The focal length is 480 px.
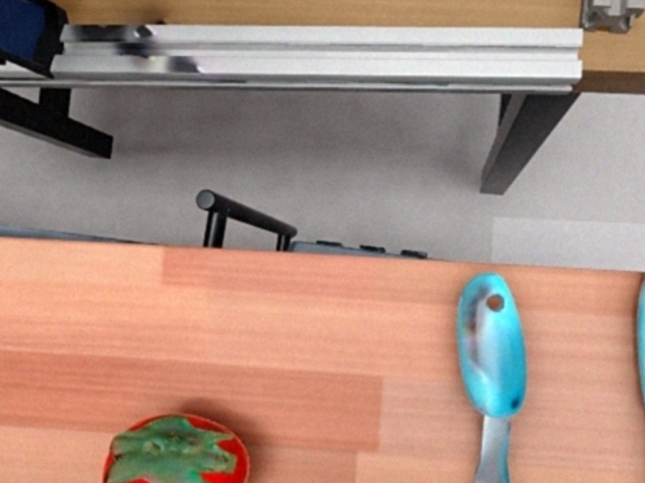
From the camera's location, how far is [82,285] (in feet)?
0.70

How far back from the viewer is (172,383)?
0.662 ft

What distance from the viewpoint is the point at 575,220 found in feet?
2.15

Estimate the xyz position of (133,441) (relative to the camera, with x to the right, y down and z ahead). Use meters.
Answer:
(-0.058, 0.065, 0.165)

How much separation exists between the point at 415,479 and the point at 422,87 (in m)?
0.16

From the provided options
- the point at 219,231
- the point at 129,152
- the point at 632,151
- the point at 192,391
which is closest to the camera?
the point at 192,391

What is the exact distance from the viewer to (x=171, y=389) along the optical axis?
0.662ft

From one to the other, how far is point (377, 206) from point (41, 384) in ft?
1.83

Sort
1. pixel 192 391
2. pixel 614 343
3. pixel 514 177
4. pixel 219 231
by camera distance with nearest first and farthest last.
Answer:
pixel 614 343, pixel 192 391, pixel 219 231, pixel 514 177

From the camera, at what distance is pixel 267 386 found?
193mm

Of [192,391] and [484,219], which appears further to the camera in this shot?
[484,219]

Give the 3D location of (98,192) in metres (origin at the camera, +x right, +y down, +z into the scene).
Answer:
(-0.330, -0.072, 0.823)

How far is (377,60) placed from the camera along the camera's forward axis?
0.645 ft

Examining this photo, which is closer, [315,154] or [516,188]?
[516,188]

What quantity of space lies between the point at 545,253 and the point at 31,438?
633mm

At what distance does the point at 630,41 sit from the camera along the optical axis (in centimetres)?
18.8

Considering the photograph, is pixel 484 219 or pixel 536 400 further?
pixel 484 219

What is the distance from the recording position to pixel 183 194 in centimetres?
79.2

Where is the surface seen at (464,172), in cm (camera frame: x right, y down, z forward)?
(21.7, -10.2, 69.7)

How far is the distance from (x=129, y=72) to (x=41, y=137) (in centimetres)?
57.8

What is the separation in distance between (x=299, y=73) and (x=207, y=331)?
11.0cm

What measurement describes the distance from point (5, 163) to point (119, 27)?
0.75 metres

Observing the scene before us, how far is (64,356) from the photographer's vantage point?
21.3cm
